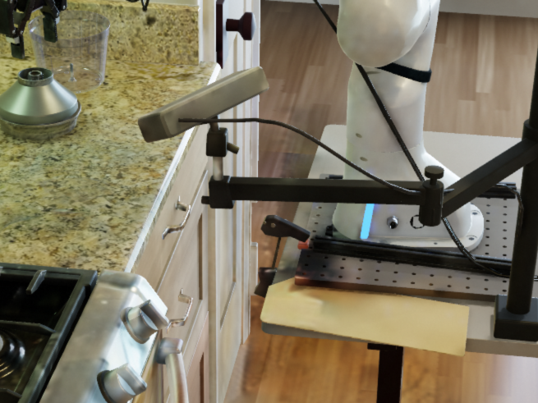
The z-distance from the camera to the grey lid @ [25, 116] is 7.4 ft.
The estimated width of the grey lid @ [25, 116] is 0.4 ft.
The depth at the flat yellow sheet @ [333, 306] is 6.6 ft.
